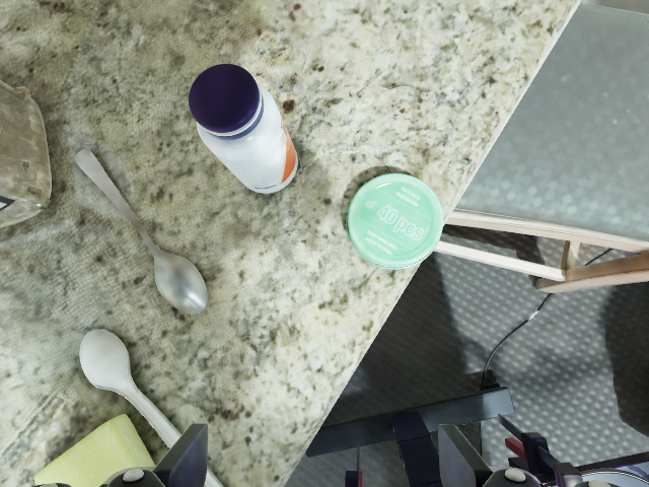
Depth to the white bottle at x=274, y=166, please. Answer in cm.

around 26.5 centimeters

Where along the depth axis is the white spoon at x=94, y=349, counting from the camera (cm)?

around 29.3 centimeters

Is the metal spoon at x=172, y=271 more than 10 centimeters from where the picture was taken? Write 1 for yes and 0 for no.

1

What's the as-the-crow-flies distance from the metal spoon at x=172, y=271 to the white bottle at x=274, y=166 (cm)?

around 11.5 centimeters

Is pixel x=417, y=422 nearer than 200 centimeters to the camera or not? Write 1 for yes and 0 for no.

1

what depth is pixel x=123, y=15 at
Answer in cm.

around 35.1 centimeters

